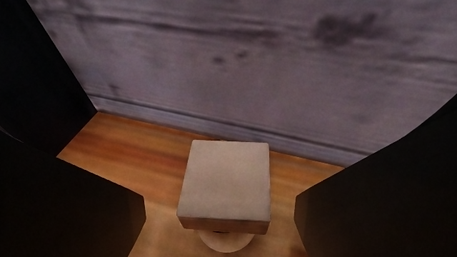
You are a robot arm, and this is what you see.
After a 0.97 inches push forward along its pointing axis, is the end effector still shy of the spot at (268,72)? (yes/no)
No.
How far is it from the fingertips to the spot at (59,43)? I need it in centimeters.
11 centimeters.
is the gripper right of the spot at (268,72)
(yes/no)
No.
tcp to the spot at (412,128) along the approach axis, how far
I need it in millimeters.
6 millimeters.
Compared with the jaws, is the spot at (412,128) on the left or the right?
Right.
